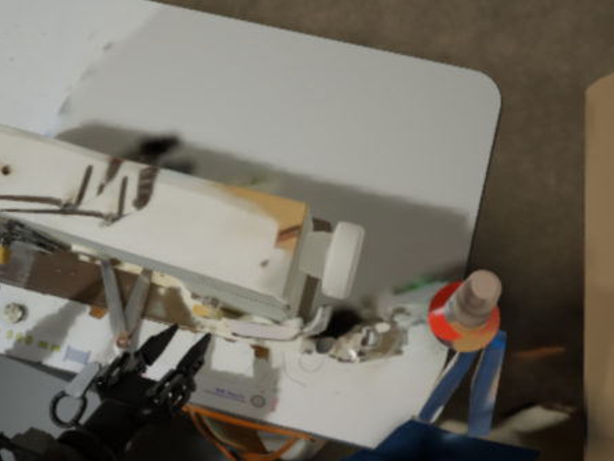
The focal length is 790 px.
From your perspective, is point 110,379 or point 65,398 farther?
point 65,398

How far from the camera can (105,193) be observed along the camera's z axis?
0.783m

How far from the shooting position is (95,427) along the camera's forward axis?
79.4 cm

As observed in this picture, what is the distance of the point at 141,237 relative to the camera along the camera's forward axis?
771 millimetres

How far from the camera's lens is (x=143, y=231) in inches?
30.40

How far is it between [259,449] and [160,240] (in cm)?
45.0

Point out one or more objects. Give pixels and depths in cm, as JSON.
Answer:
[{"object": "dark grey scissors", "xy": [87, 376], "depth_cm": 97.4}, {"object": "white sewing machine handwheel", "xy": [342, 259], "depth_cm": 77.6}, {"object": "orange trimmed bag", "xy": [287, 442], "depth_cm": 108.3}, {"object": "shiny metal sewing attachment", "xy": [372, 340], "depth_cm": 91.9}, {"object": "blue fabric strips", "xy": [488, 374], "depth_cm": 93.6}]

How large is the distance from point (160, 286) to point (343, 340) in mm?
240

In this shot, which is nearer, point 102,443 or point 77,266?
point 102,443

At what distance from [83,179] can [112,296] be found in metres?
0.249

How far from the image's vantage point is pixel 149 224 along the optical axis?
77.3 centimetres

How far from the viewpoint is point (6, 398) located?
150.1 cm

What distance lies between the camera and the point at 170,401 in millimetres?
846

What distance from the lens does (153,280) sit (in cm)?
100.4

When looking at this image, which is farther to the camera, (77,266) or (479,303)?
(77,266)

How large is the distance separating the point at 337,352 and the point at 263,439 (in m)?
0.219

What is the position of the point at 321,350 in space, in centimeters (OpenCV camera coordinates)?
(1.8, 14.5, 96.0)

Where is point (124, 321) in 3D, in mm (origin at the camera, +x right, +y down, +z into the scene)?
(-226, 113, 986)
